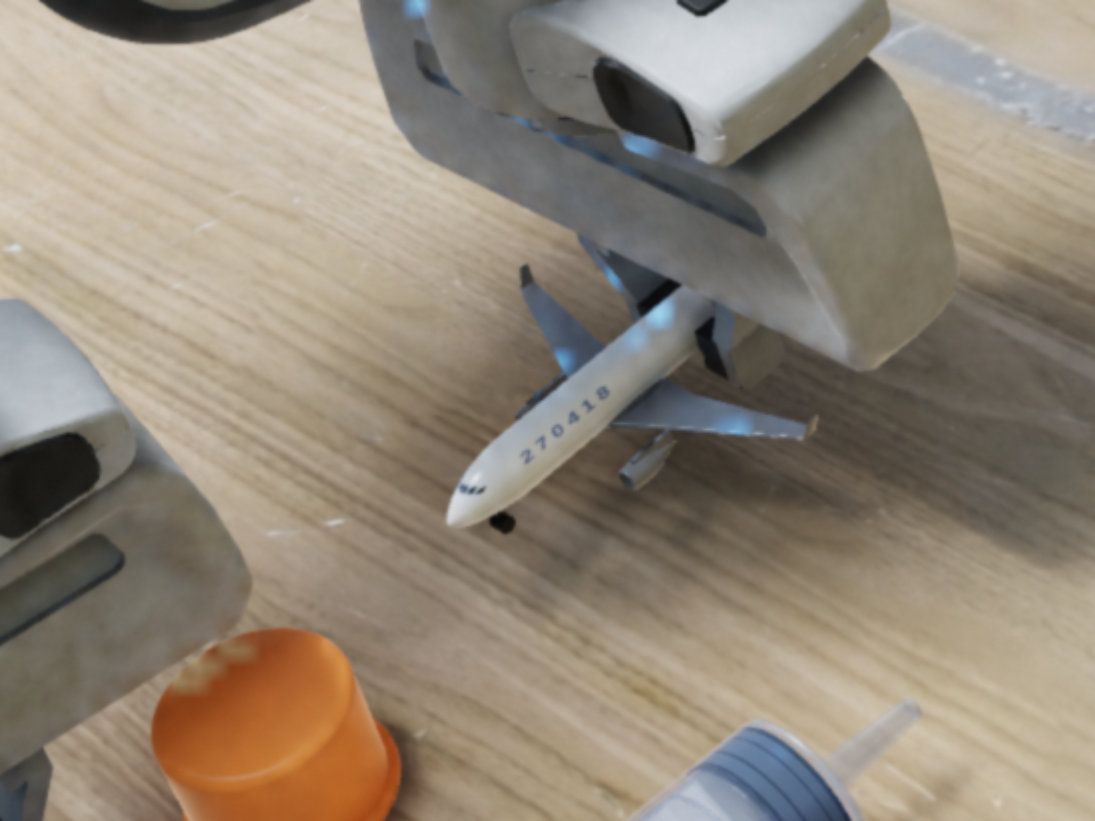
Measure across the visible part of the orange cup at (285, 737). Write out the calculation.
True size: about 6.7 cm
Edges: (151, 737), (389, 737)
Size in pixels = 389 - 151 = 238 px
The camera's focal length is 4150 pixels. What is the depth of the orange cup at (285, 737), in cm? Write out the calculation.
Depth = focal length * true size / size in pixels = 4150 * 6.7 / 238 = 116.8 cm
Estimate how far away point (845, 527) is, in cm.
114.1
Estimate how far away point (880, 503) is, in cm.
114.5
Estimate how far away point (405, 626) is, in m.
1.156
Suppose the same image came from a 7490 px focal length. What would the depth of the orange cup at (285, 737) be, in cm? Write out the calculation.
Depth = focal length * true size / size in pixels = 7490 * 6.7 / 238 = 210.9 cm
